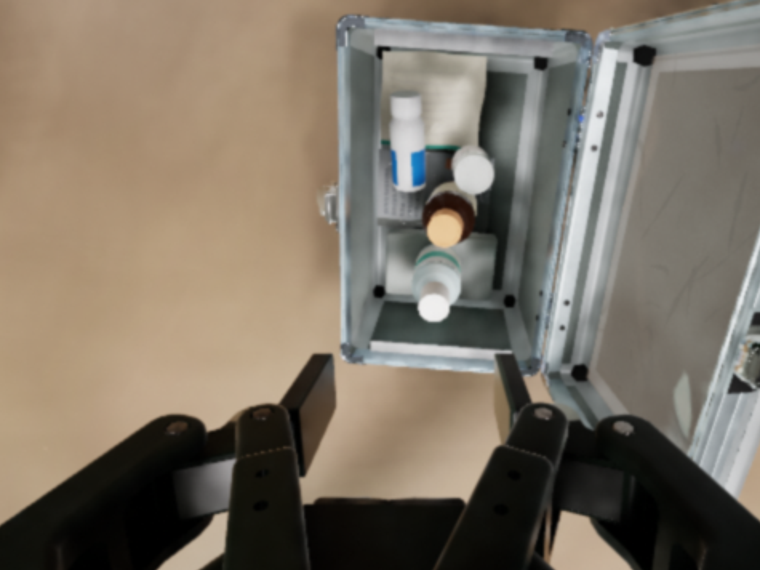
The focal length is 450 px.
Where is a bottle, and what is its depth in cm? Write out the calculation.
Position in the image: (405, 140)
Edge pixels: (404, 90), (410, 191)
Span in the image = √((410 - 404)² + (191 - 90)²) = 101 px
Real span ≈ 8.3 cm
Depth = focal length · real span / span in the image = 450 · 8.3 / 101 = 37.0 cm
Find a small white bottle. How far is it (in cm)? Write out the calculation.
Position in the image: (474, 176)
Edge pixels: (472, 145), (472, 193)
Span in the image = 193 - 145 = 48 px
Real span ≈ 4.2 cm
Depth = focal length · real span / span in the image = 450 · 4.2 / 48 = 39.4 cm
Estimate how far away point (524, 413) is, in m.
0.110
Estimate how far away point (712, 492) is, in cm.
8.5
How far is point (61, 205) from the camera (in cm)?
45.5
